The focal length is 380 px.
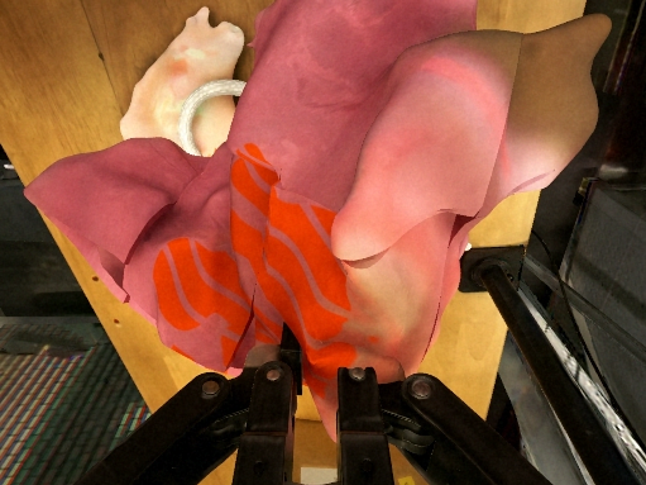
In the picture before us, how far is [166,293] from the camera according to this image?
156 millimetres

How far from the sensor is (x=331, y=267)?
0.388 feet

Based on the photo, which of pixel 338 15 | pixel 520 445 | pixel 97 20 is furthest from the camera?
pixel 520 445

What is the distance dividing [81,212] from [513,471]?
0.19 m

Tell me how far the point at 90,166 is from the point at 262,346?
0.423 ft

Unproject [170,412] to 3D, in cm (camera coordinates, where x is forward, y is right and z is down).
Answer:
(10.5, -4.2, 4.7)

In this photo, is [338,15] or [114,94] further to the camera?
[114,94]

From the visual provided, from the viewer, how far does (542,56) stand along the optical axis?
0.13 m

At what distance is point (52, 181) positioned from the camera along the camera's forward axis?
181 millimetres

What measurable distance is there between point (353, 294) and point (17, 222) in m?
0.71

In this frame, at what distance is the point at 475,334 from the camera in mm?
572

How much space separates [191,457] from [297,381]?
0.132 feet

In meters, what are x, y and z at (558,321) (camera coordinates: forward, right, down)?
(1.438, 0.891, 0.297)

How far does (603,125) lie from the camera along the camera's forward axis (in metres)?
1.28

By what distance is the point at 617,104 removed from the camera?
4.077 ft

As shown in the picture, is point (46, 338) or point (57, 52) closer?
point (57, 52)

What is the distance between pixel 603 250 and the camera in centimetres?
119.4
